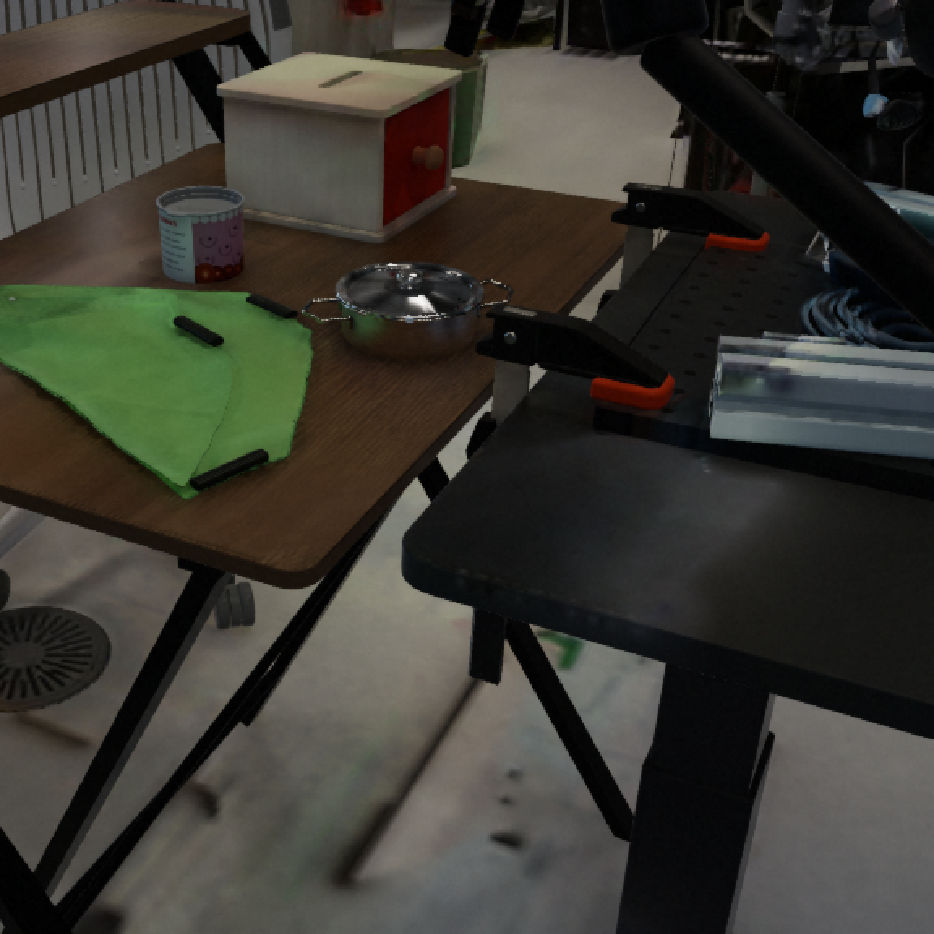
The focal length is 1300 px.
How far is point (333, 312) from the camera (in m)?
0.921
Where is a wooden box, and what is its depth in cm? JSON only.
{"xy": [359, 141], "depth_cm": 101.3}
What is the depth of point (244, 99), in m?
1.043
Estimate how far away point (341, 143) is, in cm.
102.2
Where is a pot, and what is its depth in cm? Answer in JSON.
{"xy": [433, 342], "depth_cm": 84.1}
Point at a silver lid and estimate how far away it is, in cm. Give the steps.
Position in the image: (425, 289)
Endpoints: (336, 290), (482, 290)
Span in pixels = 482 - 336 = 146 px
True span ≈ 9.7 cm
Depth = focal length * true span / span in pixels = 1300 * 9.7 / 146 = 86.4 cm
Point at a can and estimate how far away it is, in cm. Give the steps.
Position in the image: (206, 242)
Endpoints: (160, 247), (243, 244)
Span in pixels = sqrt((243 - 160)^2 + (247 - 244)^2) = 83 px
True span ≈ 6.1 cm
Depth = focal length * true span / span in pixels = 1300 * 6.1 / 83 = 95.5 cm
